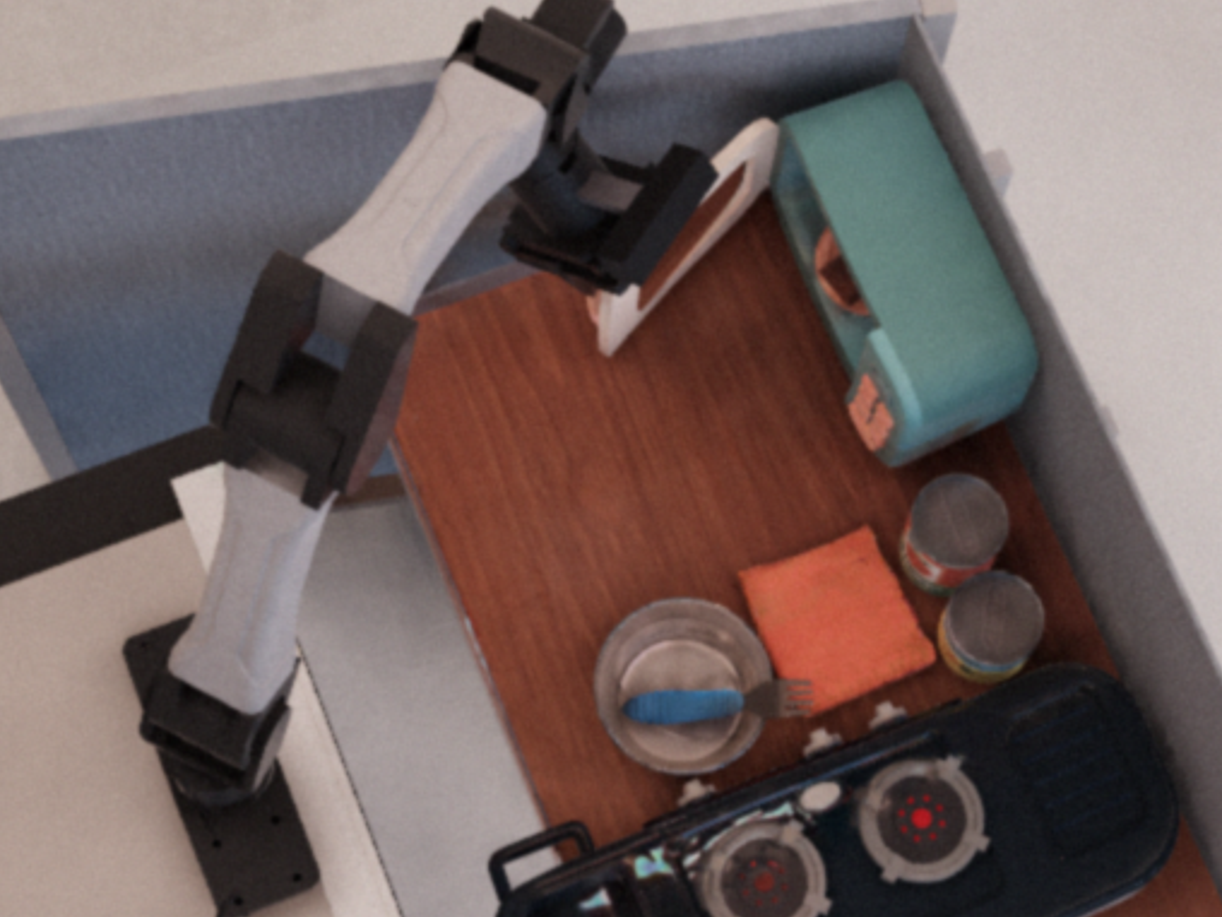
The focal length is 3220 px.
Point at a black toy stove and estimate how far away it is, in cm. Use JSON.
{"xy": [953, 836], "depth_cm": 211.1}
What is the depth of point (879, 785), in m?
2.116
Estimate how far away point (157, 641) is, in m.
2.126
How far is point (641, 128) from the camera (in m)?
2.238
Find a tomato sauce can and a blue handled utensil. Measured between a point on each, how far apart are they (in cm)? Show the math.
Tomato sauce can: at (956, 540), depth ~ 214.7 cm
Blue handled utensil: at (693, 706), depth ~ 214.6 cm
Gap across the image ~ 20.7 cm
Depth gap = 214.7 - 214.6 = 0.1 cm
Distance = sqrt(gap across the image**2 + depth gap**2) = sqrt(20.7**2 + 0.1**2) = 20.7 cm
